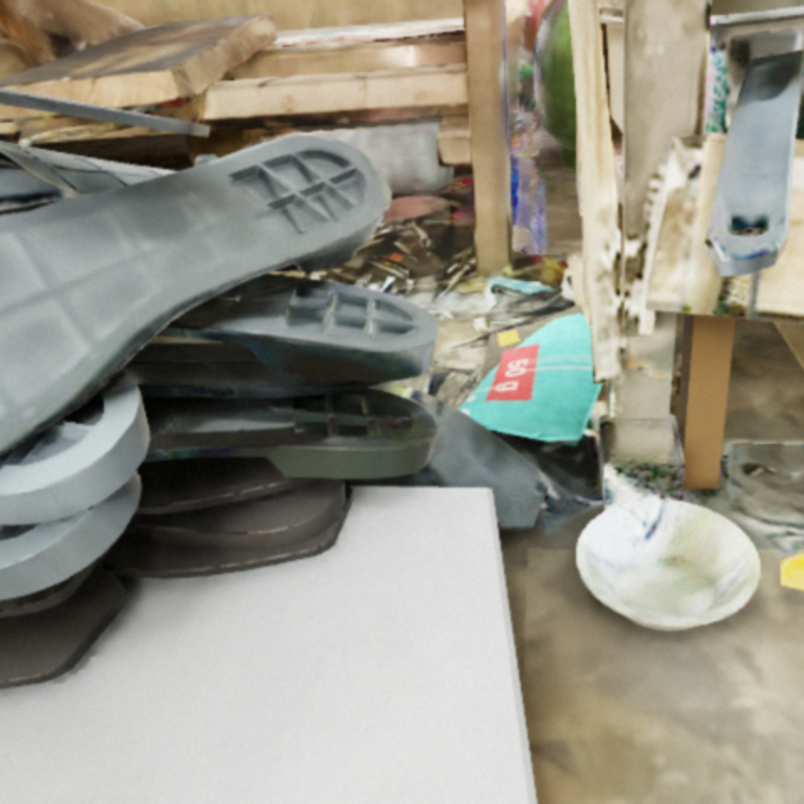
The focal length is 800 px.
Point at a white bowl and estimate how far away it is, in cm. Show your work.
Pixel: (684, 573)
Opposite edges: (576, 565), (760, 565)
Apparent span = 760 - 576 = 184 px
Physical span ≈ 8.3 cm
Distance from the camera = focal length * physical span / apparent span = 800 * 8.3 / 184 = 36.1 cm
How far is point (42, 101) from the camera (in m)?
0.24
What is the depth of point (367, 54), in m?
0.85
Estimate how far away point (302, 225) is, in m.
0.35
